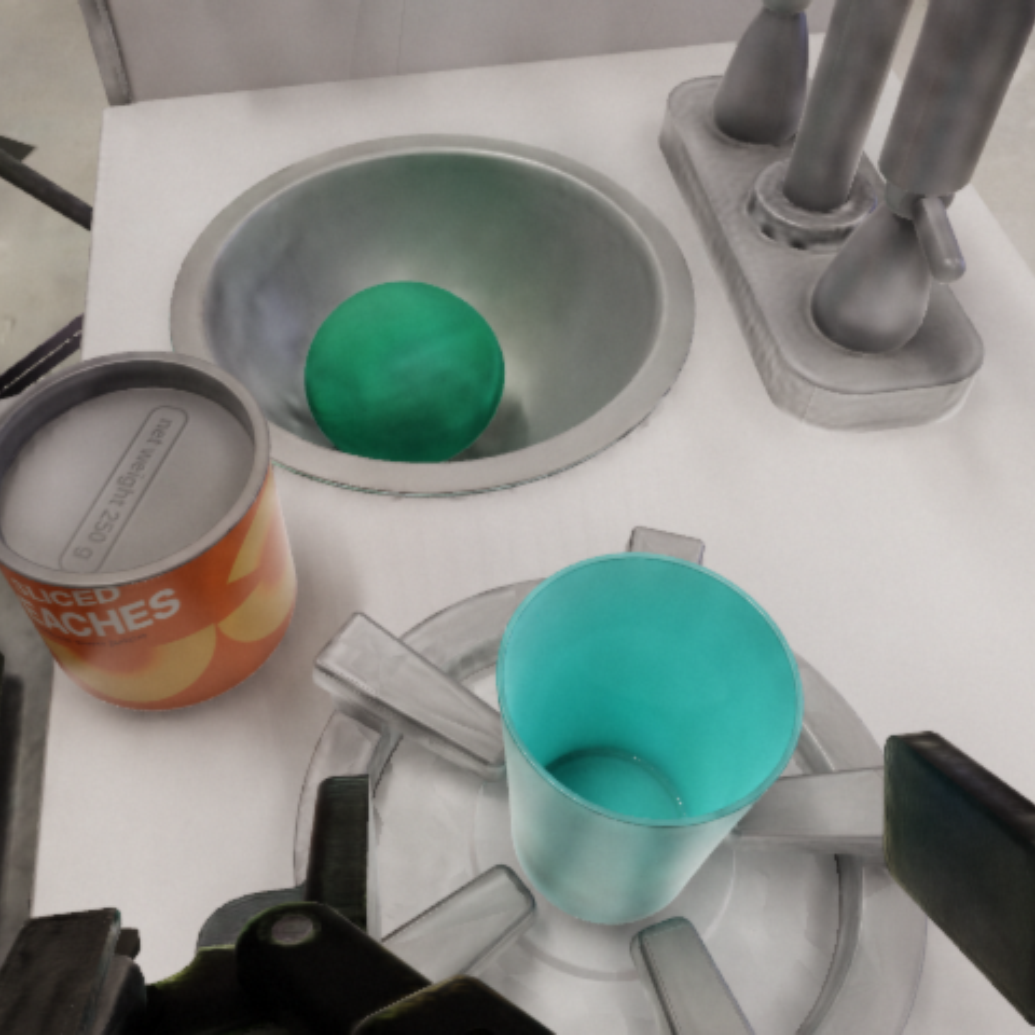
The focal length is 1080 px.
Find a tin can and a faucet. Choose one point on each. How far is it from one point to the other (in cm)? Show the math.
Tin can: at (203, 654), depth ≈ 24.5 cm
Faucet: at (967, 46), depth ≈ 20.2 cm
Offset across the image ≈ 19.3 cm
Depth offset = 24.5 - 20.2 = 4.3 cm
Distance = √(offset across the image² + depth offset²) = √(19.3² + 4.3²) = 19.8 cm
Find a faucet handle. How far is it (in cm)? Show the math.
Location: (887, 305)
Edge pixels: (849, 236), (928, 292)
Size in pixels = √((928 - 849)² + (292 - 236)²) = 97 px
Physical size ≈ 2.6 cm
Depth = focal length · physical size / size in pixels = 1080 · 2.6 / 97 = 28.9 cm
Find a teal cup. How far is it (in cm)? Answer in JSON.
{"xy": [678, 749], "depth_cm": 22.2}
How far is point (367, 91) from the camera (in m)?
0.415
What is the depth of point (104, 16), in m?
0.389
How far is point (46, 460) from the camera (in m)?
0.245
